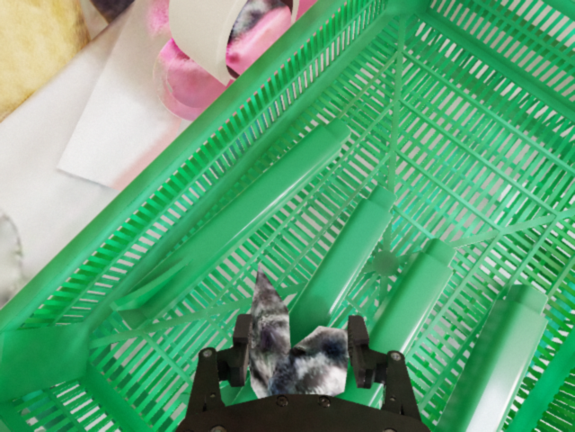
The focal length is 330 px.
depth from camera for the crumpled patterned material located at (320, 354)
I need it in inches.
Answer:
Around 6.7 inches.
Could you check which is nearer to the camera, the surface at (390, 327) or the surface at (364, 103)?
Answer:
The surface at (390, 327).
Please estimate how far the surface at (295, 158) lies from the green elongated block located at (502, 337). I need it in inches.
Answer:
Around 6.4 inches.
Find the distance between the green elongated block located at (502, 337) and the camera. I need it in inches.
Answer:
Around 7.5 inches.
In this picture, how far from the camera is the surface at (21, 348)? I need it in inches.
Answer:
Around 6.8 inches.
